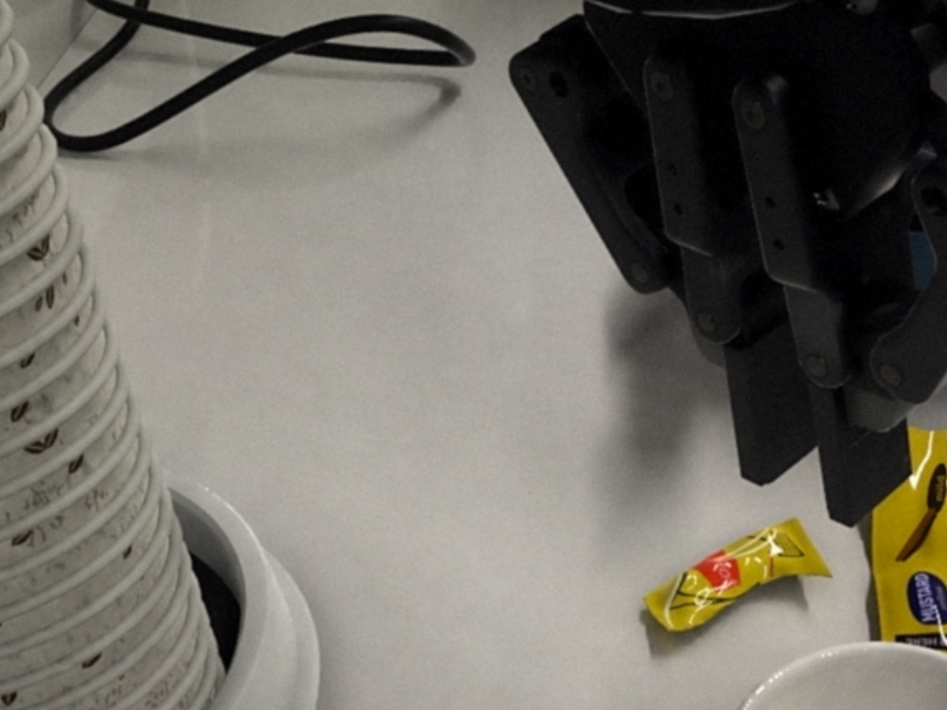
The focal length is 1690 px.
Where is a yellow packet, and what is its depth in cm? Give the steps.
Position in the image: (700, 599)
Endpoints: (648, 609), (815, 546)
Size in the image = √((815 - 648)² + (609 - 546)²) = 178 px
Real size ≈ 5.3 cm
Distance from the camera = focal length · real size / size in the image = 1690 · 5.3 / 178 = 50.3 cm
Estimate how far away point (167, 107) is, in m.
0.812
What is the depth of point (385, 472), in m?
0.567
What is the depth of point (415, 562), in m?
0.522
